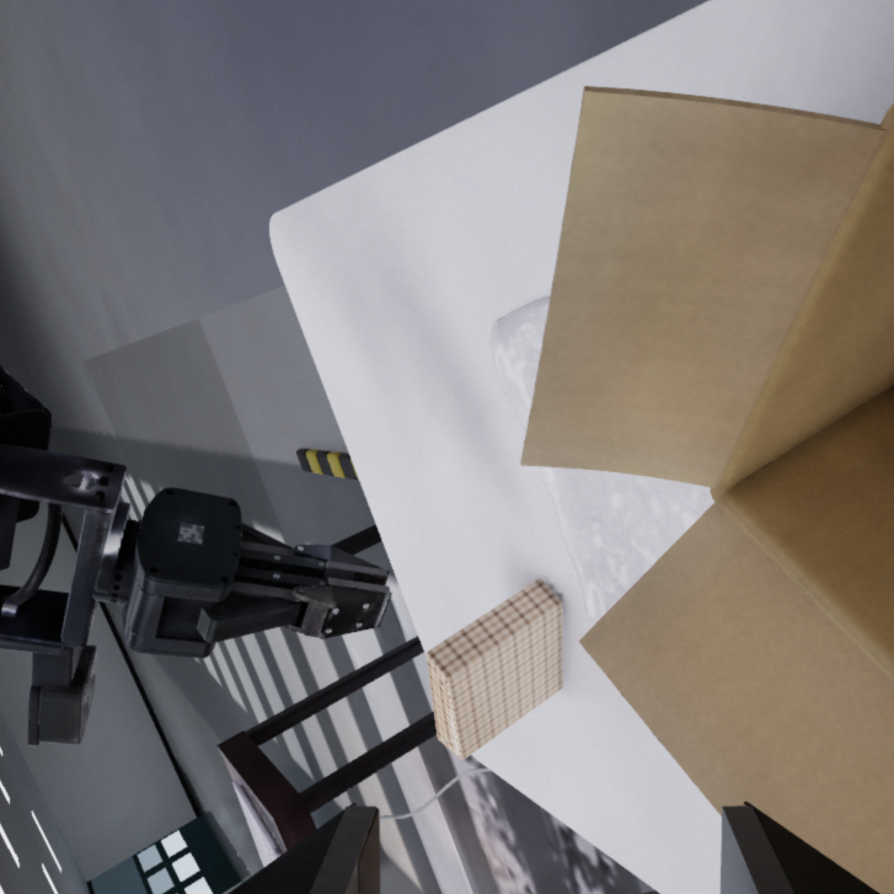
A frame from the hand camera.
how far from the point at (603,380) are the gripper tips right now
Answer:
123 millimeters
